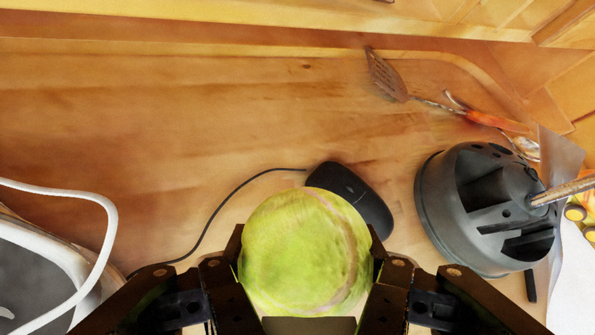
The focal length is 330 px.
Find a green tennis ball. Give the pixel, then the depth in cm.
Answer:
(323, 235), 12.9 cm

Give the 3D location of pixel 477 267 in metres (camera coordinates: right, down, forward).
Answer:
(0.207, 0.115, 0.377)

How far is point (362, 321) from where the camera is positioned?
8.8cm

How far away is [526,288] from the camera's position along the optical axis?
0.416m

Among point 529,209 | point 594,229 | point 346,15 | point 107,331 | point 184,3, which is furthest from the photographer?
point 594,229

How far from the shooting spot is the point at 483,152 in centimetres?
38.4

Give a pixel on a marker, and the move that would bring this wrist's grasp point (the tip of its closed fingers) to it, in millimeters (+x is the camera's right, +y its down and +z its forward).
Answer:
[531, 283], offset (291, 109, 239)

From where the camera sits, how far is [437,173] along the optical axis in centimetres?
39.1

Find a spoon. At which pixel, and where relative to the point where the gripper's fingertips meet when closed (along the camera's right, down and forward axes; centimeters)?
[530,151], offset (38.6, -6.4, 37.3)

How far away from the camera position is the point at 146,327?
0.122 m

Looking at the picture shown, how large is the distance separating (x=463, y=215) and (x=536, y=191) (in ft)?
0.283

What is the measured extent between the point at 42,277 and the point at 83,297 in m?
0.095

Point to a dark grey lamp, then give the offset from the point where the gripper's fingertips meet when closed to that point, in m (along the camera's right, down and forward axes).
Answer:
(511,227), offset (0.242, 0.031, 0.202)

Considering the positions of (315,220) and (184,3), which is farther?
(184,3)

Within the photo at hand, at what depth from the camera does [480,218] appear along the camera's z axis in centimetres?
34.8

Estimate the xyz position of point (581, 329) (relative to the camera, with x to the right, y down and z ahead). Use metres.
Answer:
(0.367, 0.209, 0.424)

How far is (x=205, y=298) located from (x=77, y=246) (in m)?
0.179

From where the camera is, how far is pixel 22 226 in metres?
0.175

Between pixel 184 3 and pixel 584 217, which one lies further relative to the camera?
pixel 584 217

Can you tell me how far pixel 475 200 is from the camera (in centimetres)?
38.6

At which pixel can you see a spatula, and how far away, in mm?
[493,120], 517 mm

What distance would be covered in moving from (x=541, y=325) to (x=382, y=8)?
249mm
